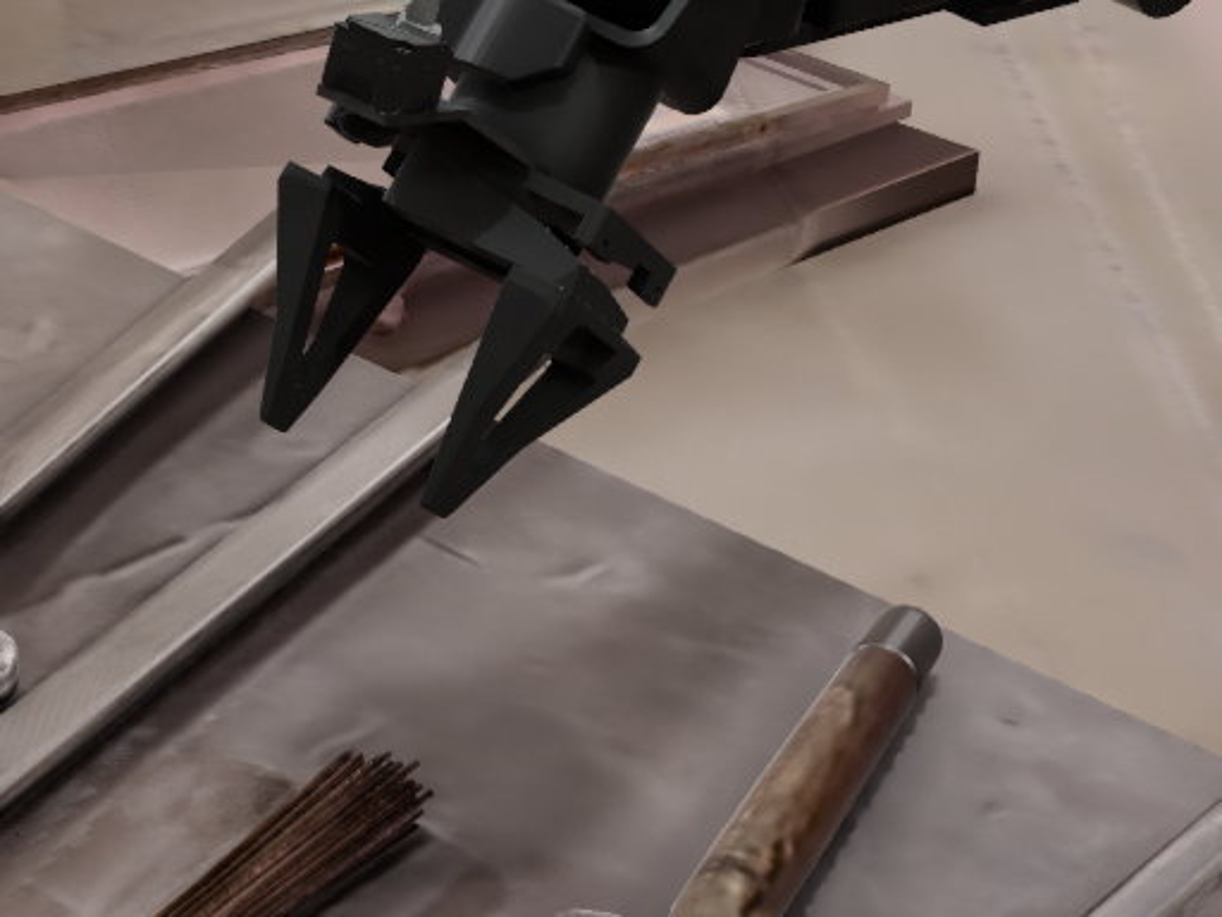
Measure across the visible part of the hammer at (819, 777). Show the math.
Actual size ≈ 3.0 cm
Endpoints: (778, 751), (853, 800)
Size in pixels = √((853 − 778)² + (800 − 751)²) = 90 px
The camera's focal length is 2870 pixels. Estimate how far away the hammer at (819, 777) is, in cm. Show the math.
Distance from the camera = focal length × actual size ÷ size in pixels = 2870 × 3.0 ÷ 90 = 95.7 cm
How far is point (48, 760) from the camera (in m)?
0.952
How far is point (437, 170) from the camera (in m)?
0.847
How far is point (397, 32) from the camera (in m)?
0.786
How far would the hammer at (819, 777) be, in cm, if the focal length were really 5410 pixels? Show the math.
Distance from the camera = focal length × actual size ÷ size in pixels = 5410 × 3.0 ÷ 90 = 180.3 cm
